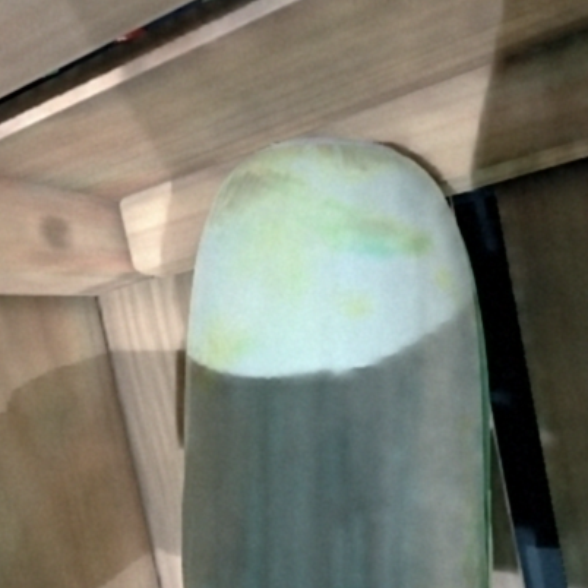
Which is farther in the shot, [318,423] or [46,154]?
[46,154]

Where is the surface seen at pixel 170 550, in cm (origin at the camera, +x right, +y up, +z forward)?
(-4.4, -9.5, 19.8)

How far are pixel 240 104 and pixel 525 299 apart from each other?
8.6cm

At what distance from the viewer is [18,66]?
0.358 feet

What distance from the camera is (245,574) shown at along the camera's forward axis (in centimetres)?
9.7

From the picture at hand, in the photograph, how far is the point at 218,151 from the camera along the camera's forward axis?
161 millimetres

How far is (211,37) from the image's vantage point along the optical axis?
10.9cm

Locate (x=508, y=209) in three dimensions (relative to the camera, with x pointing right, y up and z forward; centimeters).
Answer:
(5.8, 2.2, 14.4)

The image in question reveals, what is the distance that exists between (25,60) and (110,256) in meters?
0.076

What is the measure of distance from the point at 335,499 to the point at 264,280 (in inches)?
1.62

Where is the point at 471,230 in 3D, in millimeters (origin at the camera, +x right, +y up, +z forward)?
(59, 20, 177)

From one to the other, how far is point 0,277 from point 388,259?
0.352 ft

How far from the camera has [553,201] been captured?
5.46 inches

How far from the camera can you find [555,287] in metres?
0.138

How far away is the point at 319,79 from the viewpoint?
0.424ft

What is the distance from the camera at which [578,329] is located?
0.442 ft

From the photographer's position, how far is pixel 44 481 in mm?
174

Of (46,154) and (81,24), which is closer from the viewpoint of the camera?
(81,24)

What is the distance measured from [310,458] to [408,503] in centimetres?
2.1

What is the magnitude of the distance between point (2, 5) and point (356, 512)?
0.097 m
